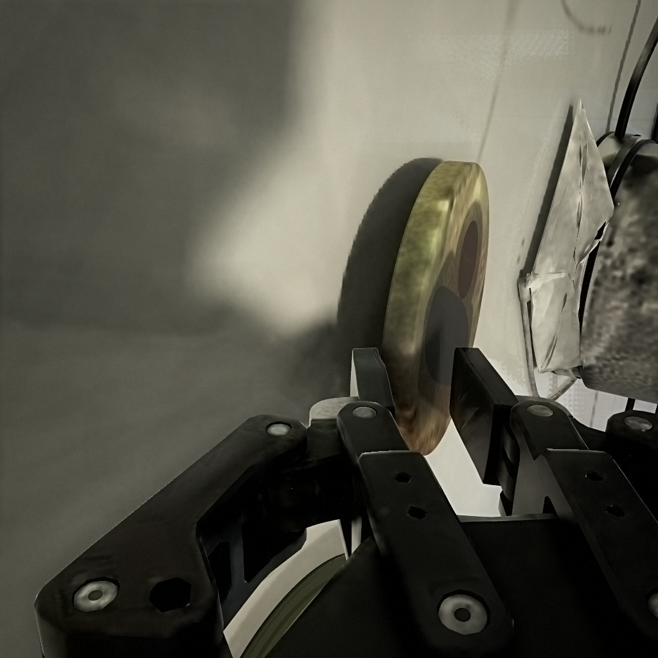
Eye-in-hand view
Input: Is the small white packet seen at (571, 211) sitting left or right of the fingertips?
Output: Right
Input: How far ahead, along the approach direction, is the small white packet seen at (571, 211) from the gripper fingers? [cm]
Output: ~14.8 cm
